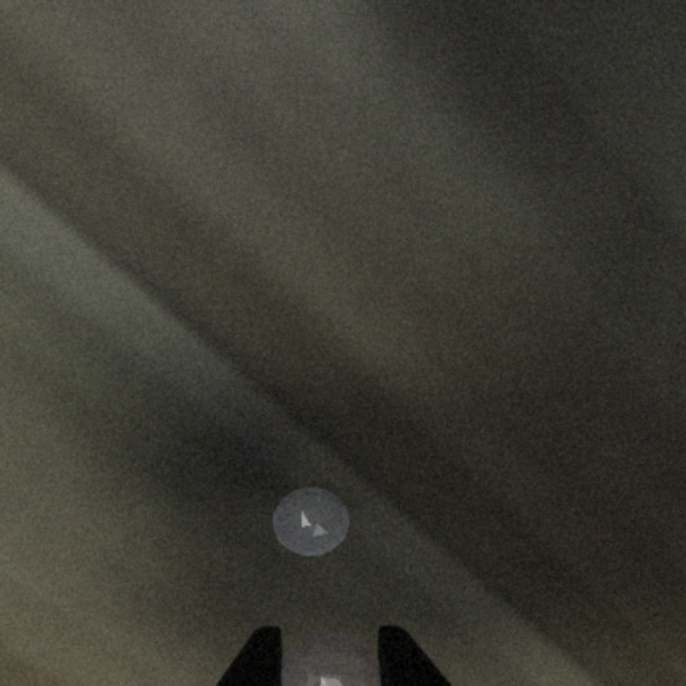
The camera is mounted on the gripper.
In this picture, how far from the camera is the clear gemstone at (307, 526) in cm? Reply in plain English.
The image puts the clear gemstone at (307, 526) at a depth of 13.0 centimetres.

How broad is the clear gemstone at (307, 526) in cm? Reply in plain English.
A grasp on the clear gemstone at (307, 526) requires a jaw opening of about 1.2 centimetres.

